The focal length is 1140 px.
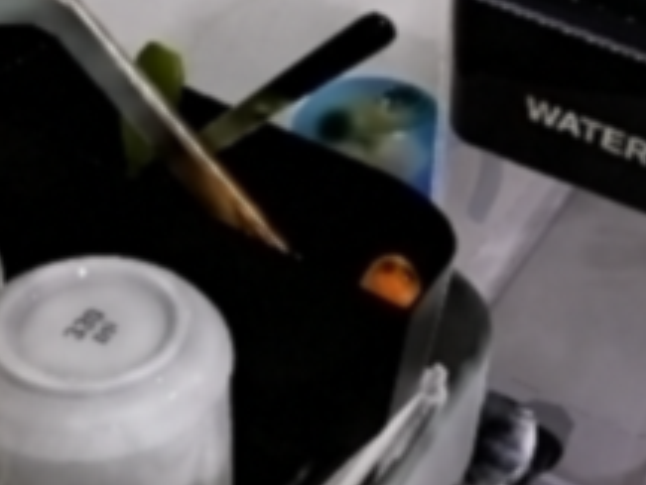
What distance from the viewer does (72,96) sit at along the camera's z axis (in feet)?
1.548

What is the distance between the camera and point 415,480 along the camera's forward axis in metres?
0.361

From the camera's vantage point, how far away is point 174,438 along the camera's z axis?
35.3 centimetres

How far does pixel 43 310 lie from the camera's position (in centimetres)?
37.2

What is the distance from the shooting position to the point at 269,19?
0.763 meters

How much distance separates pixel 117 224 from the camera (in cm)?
41.8

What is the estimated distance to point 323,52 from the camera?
0.370 meters
